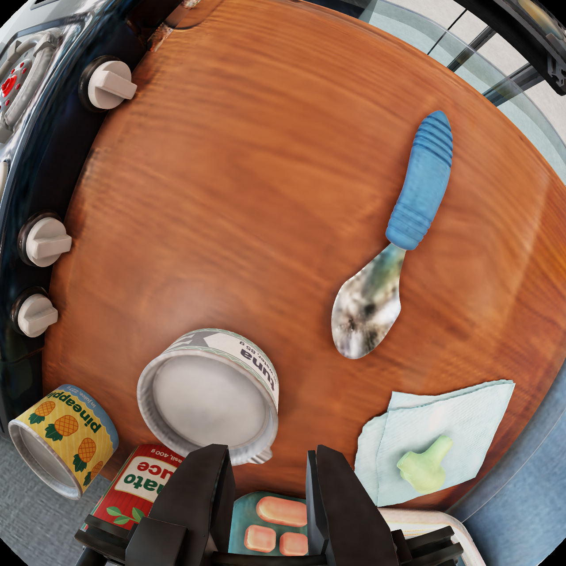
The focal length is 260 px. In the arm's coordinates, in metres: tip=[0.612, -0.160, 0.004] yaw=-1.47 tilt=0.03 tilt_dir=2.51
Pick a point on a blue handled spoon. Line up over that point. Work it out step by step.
Blue handled spoon: pixel (361, 323)
Spot straight below the gripper: (273, 424)
Gap right in the picture ≈ 0.040 m
Gap up in the picture ≈ 0.037 m
Picture right, in the arm's axes = (cos(yaw), sin(yaw)) = (cos(-1.47), sin(-1.47)) = (0.101, -0.995)
Picture up, in the arm's axes = (-sin(yaw), cos(yaw)) = (0.995, 0.101)
Move = gap right × picture right + gap up × picture up = 0.040 × (0.101, -0.995) + 0.037 × (0.995, 0.101) = (0.041, -0.036) m
New position = tip + move = (0.612, -0.160) + (0.041, -0.036) = (0.653, -0.196) m
Distance to move = √(0.041² + (-0.036)²) = 0.055 m
Lined up to begin with (within 0.02 m)? 0.055 ≥ 0.02, so no
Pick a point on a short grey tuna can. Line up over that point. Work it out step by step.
Short grey tuna can: pixel (203, 393)
Spot straight below the gripper: (273, 424)
Gap right in the picture ≈ -0.033 m
Gap up in the picture ≈ 0.008 m
Picture right, in the arm's axes = (cos(yaw), sin(yaw)) = (cos(-1.47), sin(-1.47)) = (0.101, -0.995)
Picture up, in the arm's axes = (-sin(yaw), cos(yaw)) = (0.995, 0.101)
Move = gap right × picture right + gap up × picture up = -0.033 × (0.101, -0.995) + 0.008 × (0.995, 0.101) = (0.005, 0.034) m
New position = tip + move = (0.612, -0.160) + (0.005, 0.034) = (0.617, -0.126) m
Distance to move = √(0.005² + 0.034²) = 0.034 m
Lined up to begin with (within 0.02 m)? 0.034 ≥ 0.02, so no
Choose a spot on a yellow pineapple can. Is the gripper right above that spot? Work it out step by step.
Yellow pineapple can: pixel (78, 427)
Spot straight below the gripper: (273, 424)
Gap right in the picture ≈ -0.123 m
Gap up in the picture ≈ -0.031 m
Picture right, in the arm's axes = (cos(yaw), sin(yaw)) = (cos(-1.47), sin(-1.47)) = (0.101, -0.995)
Picture up, in the arm's axes = (-sin(yaw), cos(yaw)) = (0.995, 0.101)
Move = gap right × picture right + gap up × picture up = -0.123 × (0.101, -0.995) + (-0.031) × (0.995, 0.101) = (-0.043, 0.119) m
New position = tip + move = (0.612, -0.160) + (-0.043, 0.119) = (0.569, -0.041) m
Distance to move = √((-0.043)² + 0.119²) = 0.127 m
Lined up (within 0.02 m)? 0.127 ≥ 0.02, so no
